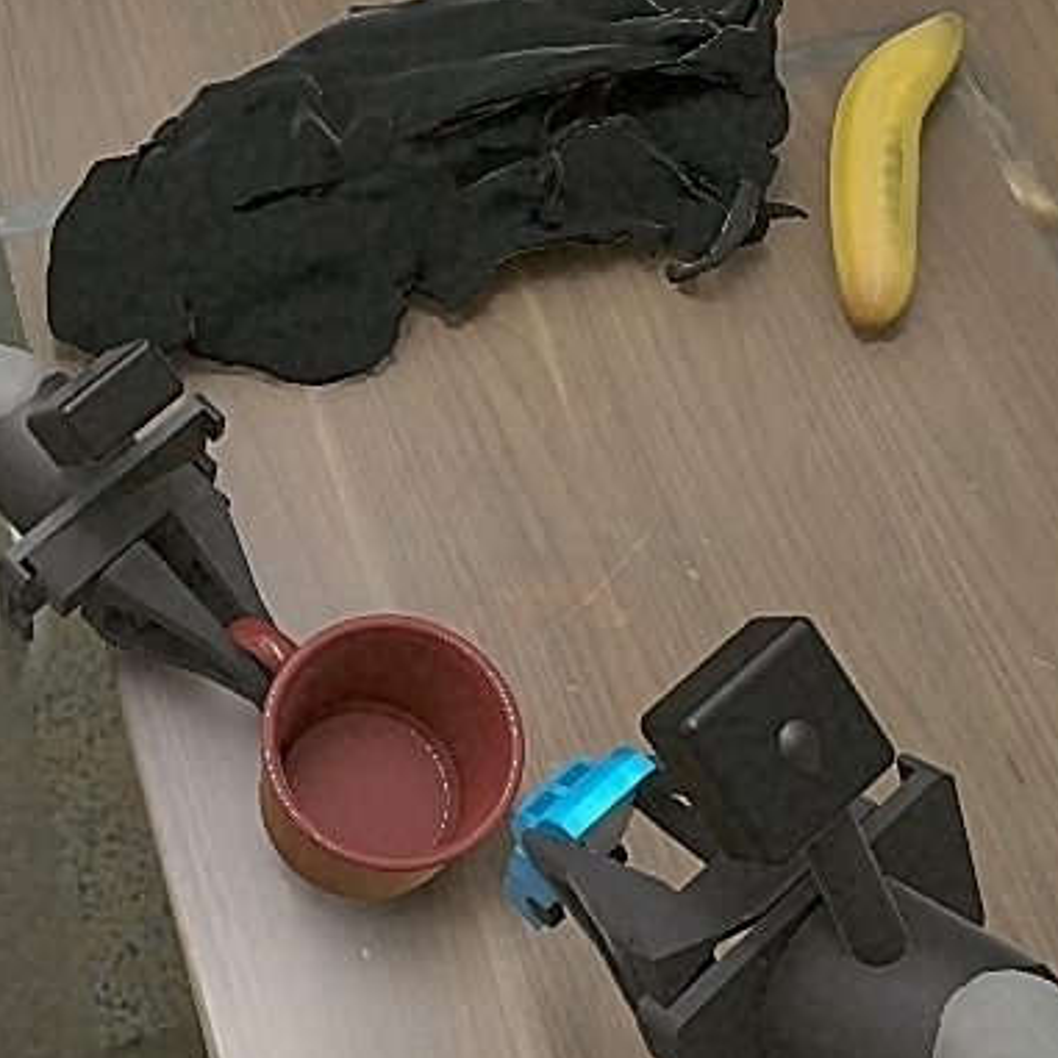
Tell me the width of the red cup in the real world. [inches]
3.7 inches
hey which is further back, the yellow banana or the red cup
the yellow banana
